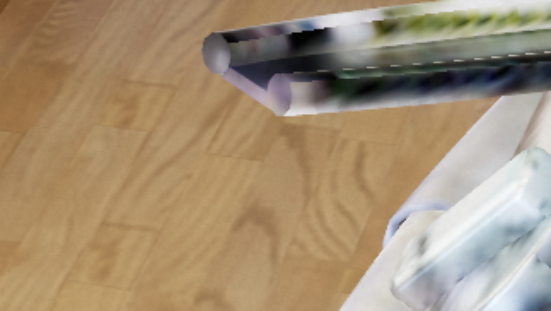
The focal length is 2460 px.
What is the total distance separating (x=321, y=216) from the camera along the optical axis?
7.175 feet

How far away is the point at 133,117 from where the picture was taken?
233.2 cm

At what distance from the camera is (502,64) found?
344mm

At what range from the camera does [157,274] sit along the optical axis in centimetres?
211.8

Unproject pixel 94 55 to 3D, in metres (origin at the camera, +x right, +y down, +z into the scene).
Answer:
(-0.178, -0.098, 2.429)

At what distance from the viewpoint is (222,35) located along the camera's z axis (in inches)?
13.06

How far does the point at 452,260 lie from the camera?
0.54m

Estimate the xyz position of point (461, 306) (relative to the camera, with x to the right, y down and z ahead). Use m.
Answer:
(0.040, 0.033, 0.530)

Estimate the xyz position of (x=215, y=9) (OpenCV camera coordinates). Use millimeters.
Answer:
(-61, -148, 2502)

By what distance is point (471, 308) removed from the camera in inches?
20.65

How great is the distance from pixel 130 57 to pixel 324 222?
0.35 m

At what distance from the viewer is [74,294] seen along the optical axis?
6.874 feet

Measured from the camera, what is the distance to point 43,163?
226.8 cm

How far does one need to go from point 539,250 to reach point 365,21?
0.18 meters
